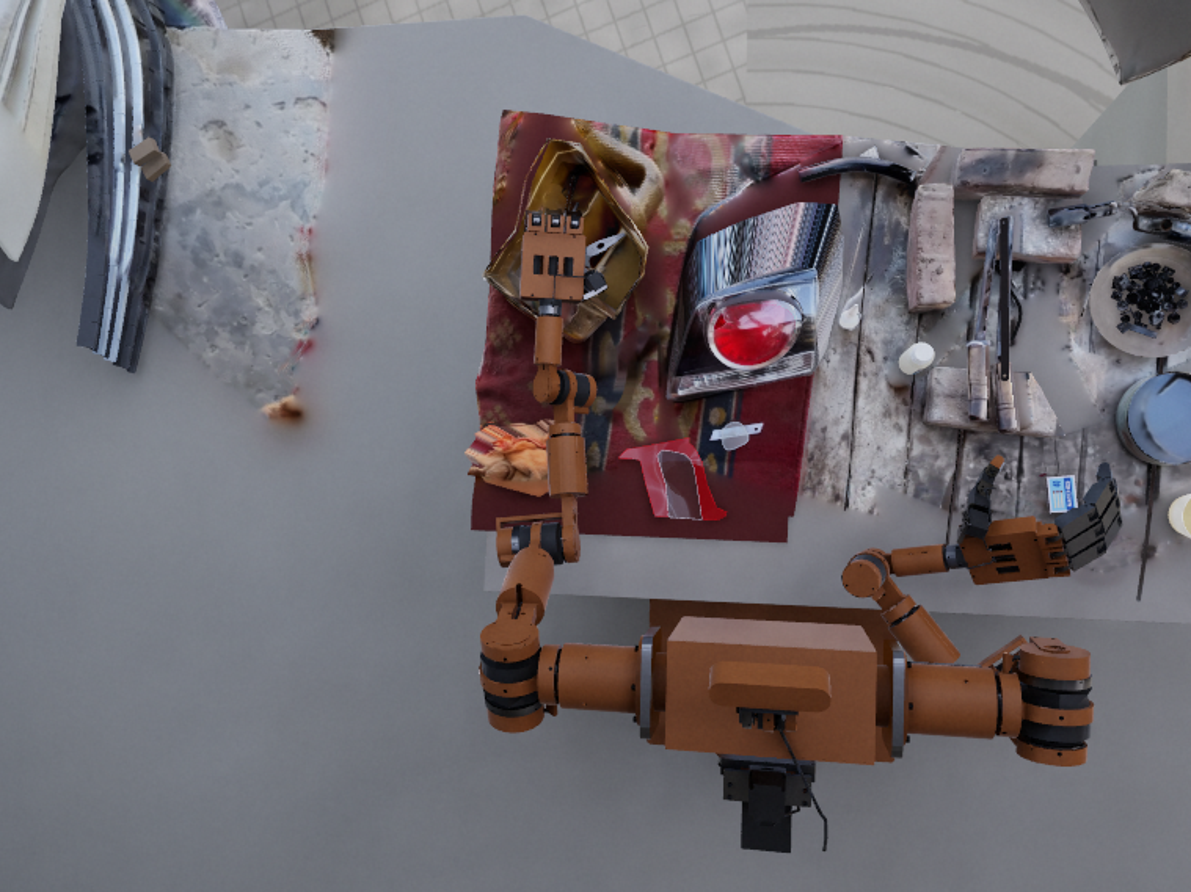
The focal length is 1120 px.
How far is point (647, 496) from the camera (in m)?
2.231
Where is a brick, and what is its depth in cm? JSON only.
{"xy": [931, 207], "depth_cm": 202.0}
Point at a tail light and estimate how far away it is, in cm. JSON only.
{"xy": [777, 311], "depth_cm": 202.4}
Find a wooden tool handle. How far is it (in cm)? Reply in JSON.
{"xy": [1006, 424], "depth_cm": 199.3}
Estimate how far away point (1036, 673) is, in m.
1.582
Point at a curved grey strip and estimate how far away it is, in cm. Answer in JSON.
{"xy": [121, 278], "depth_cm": 325.7}
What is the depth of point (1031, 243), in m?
2.027
